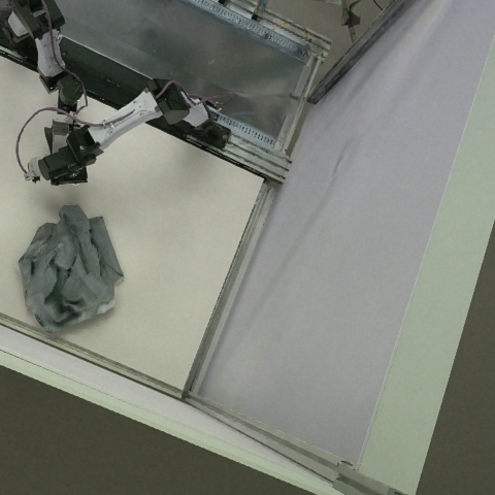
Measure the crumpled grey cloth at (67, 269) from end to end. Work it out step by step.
Real span ≈ 31.0 cm
Edge pixels: (50, 222), (85, 319)
Span in the image = sqrt((85 - 50)^2 + (319 - 222)^2) = 103 px
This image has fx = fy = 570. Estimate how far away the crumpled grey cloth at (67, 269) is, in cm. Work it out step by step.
Depth = focal length * real span / span in the image = 570 * 31.0 / 103 = 171.6 cm
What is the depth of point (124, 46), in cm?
182.3
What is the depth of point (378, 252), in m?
0.93
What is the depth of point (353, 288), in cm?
97.0
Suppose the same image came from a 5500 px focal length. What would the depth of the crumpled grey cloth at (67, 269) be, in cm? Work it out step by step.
Depth = focal length * real span / span in the image = 5500 * 31.0 / 103 = 1655.3 cm
